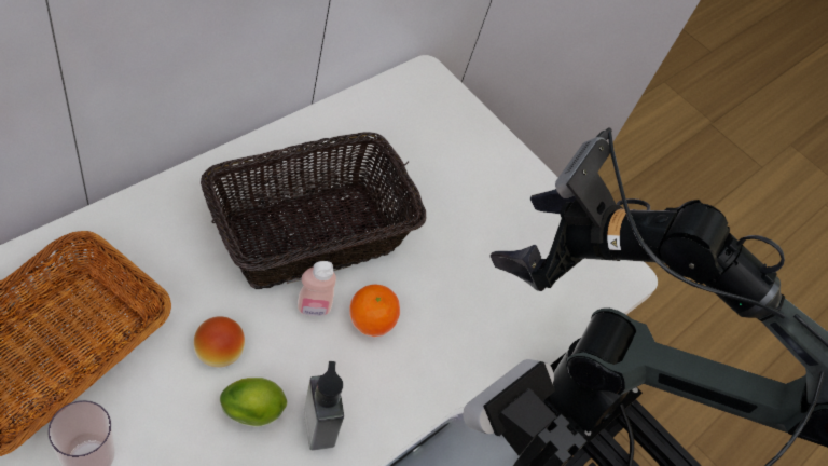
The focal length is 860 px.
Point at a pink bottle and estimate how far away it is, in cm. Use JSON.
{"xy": [319, 293], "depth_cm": 120.3}
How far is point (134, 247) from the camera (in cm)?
126.6
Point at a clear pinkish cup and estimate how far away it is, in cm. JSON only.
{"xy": [88, 437], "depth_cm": 108.9}
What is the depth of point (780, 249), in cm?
85.4
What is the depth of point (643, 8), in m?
1.713
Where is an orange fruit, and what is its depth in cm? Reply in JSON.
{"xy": [380, 305], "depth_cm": 121.5}
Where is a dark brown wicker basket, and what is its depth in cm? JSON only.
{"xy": [390, 236], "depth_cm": 124.2}
